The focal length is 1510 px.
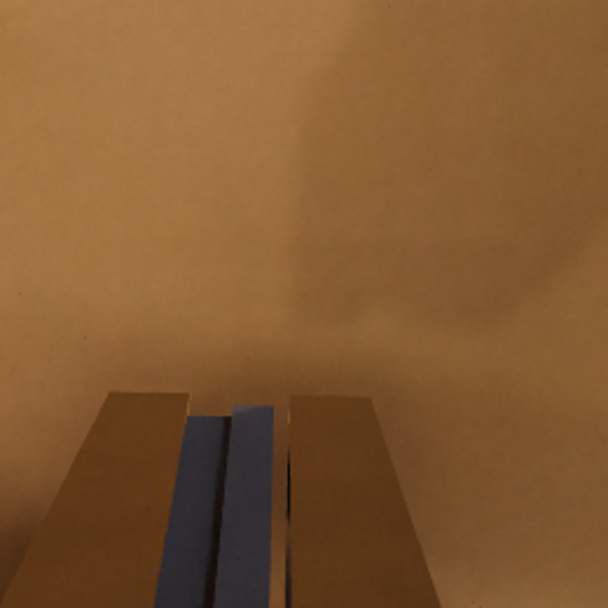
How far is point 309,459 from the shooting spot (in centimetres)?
6.8

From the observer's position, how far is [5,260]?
101 millimetres

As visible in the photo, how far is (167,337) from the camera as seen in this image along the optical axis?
102 mm

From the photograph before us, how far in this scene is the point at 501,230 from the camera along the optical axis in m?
0.101

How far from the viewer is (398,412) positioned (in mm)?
104

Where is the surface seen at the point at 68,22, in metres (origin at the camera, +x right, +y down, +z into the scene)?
(-0.015, -0.018, 0.097)

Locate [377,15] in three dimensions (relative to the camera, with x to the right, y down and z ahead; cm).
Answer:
(0.5, -1.9, 9.7)

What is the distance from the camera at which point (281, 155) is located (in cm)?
9.9

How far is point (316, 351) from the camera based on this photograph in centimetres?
10.3

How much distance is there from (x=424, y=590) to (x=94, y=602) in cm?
1.2

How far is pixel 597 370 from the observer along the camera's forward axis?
0.339ft

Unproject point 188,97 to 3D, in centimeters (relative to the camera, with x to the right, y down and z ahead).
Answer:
(-0.8, -1.4, 9.8)

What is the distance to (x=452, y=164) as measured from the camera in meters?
0.099
